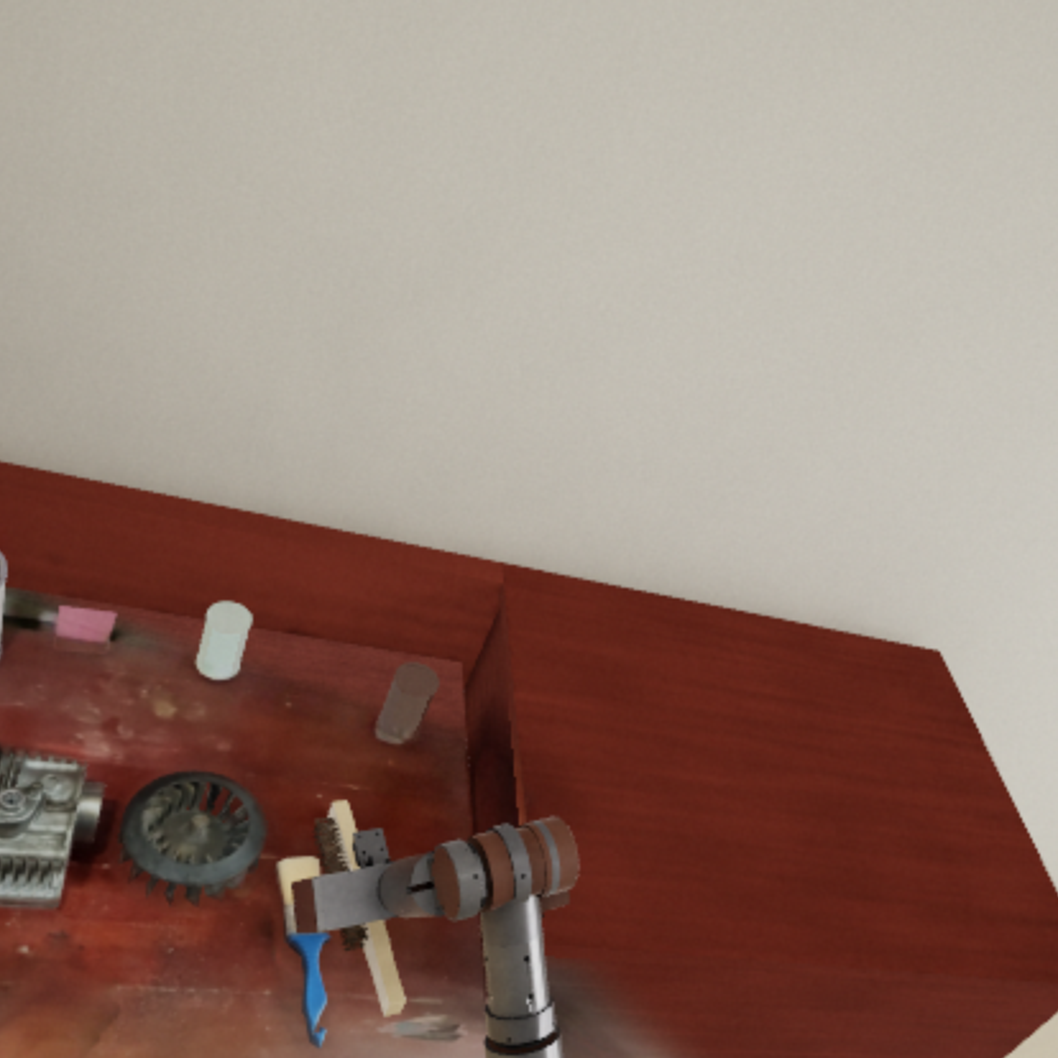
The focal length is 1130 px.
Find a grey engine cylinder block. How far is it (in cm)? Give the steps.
Position in the image: (19, 857)
Edge pixels: (19, 906), (49, 756)
Apparent size = √((49 - 19)² + (906 - 756)²) = 153 px
True size ≈ 13.5 cm
Distance from the camera = focal length × true size / apparent size = 1130 × 13.5 / 153 = 99.7 cm
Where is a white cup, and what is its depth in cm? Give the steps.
Position in the image: (223, 647)
Edge pixels: (214, 679), (233, 603)
Apparent size = √((233 - 214)² + (679 - 603)²) = 78 px
True size ≈ 9.2 cm
Distance from the camera = focal length × true size / apparent size = 1130 × 9.2 / 78 = 133.3 cm
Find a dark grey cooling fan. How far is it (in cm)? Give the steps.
Position in the image: (172, 831)
Edge pixels: (123, 822), (260, 856)
Apparent size = √((260 - 123)² + (856 - 822)²) = 141 px
True size ≈ 13.3 cm
Distance from the camera = focal length × true size / apparent size = 1130 × 13.3 / 141 = 106.6 cm
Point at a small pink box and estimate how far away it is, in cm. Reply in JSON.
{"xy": [93, 632], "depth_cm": 127.6}
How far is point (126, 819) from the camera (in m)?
1.099
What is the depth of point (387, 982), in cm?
101.5
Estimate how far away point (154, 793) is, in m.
1.127
